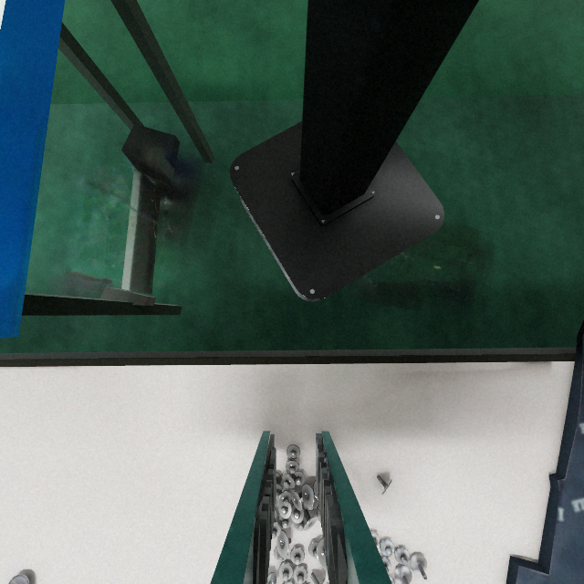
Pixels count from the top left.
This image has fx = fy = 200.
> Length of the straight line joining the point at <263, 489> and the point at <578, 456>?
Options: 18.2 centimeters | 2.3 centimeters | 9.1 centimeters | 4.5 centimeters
18.2 centimeters
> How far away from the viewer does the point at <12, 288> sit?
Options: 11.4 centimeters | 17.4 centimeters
17.4 centimeters
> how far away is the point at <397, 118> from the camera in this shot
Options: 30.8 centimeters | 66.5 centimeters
30.8 centimeters
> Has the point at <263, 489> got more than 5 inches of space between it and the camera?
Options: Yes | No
No
